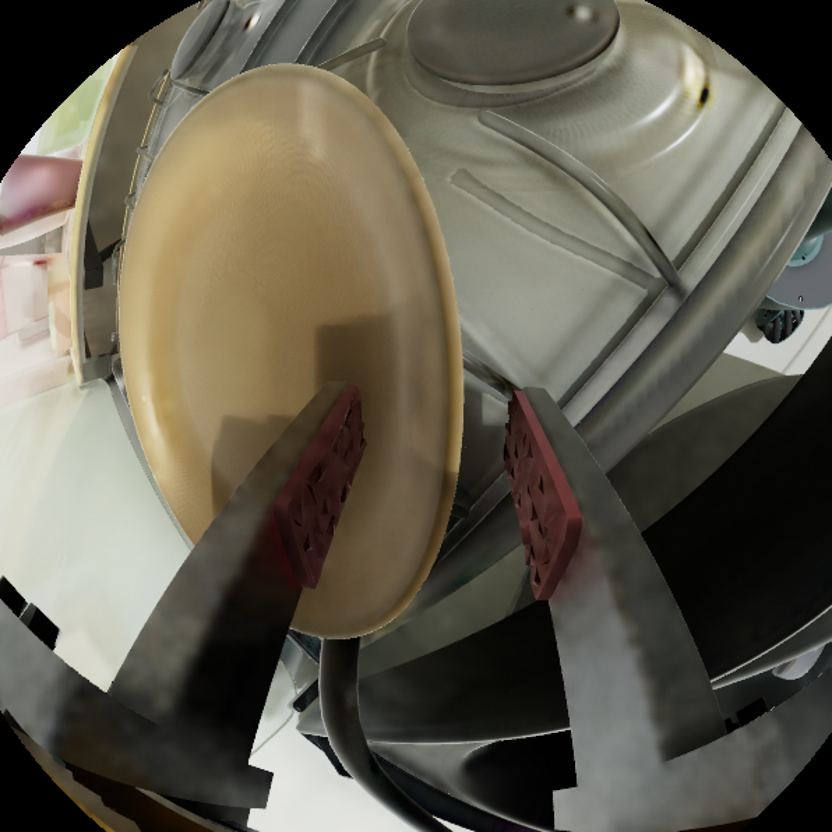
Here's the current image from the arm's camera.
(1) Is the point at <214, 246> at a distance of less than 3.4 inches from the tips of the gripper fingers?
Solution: No
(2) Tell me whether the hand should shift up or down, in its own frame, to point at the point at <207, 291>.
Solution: Up
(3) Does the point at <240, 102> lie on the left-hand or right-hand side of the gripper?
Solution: Left
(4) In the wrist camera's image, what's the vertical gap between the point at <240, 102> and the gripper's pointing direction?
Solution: Up by 4.0 inches
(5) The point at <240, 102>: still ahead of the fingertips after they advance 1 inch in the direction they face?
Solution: Yes
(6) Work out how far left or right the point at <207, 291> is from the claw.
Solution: Left by 4.4 inches
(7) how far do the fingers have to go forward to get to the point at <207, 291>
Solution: 3.1 inches
